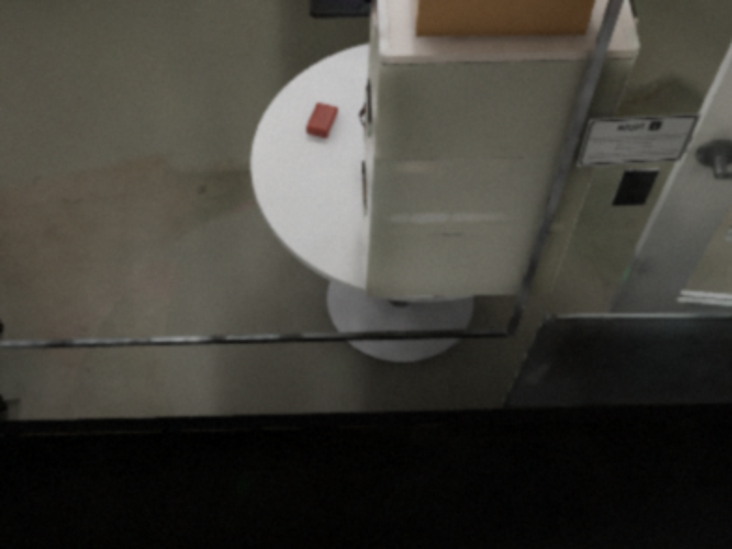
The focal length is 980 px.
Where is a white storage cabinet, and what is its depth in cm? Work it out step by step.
Location: (478, 157)
Edge pixels: (364, 135), (548, 191)
Apparent size = sqrt((548 - 364)**2 + (191 - 135)**2) = 192 px
Actual size ~ 41.7 cm
Distance from the camera = focal length * actual size / apparent size = 980 * 41.7 / 192 = 212.8 cm
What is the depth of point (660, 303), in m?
2.936
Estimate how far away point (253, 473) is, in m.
3.056
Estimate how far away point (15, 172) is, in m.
3.699
